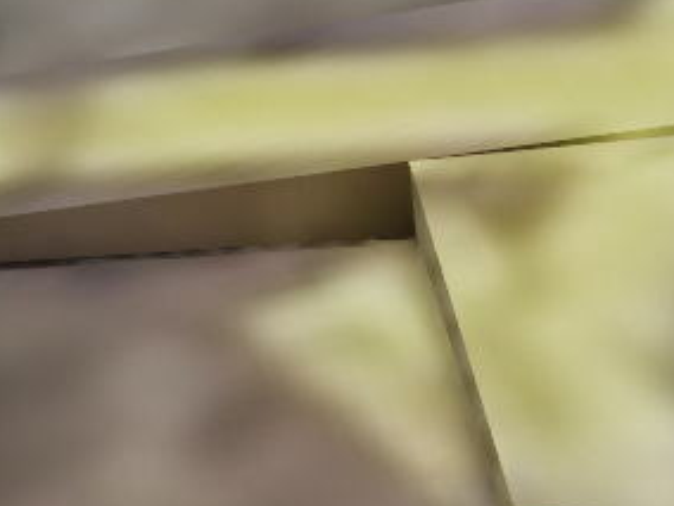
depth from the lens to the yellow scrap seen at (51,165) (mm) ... 187
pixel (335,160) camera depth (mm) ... 181
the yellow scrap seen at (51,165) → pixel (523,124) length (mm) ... 44
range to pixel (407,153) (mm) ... 180
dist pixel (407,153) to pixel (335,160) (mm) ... 6
